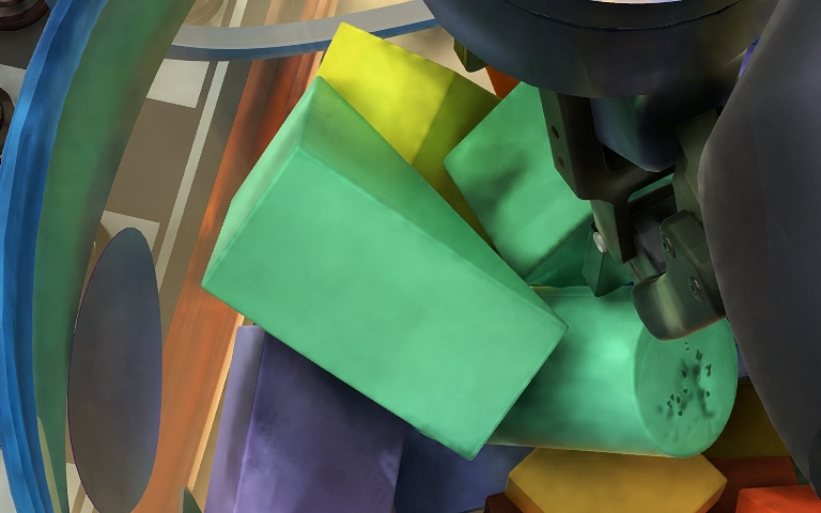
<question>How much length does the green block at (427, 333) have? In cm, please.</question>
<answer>8.0</answer>
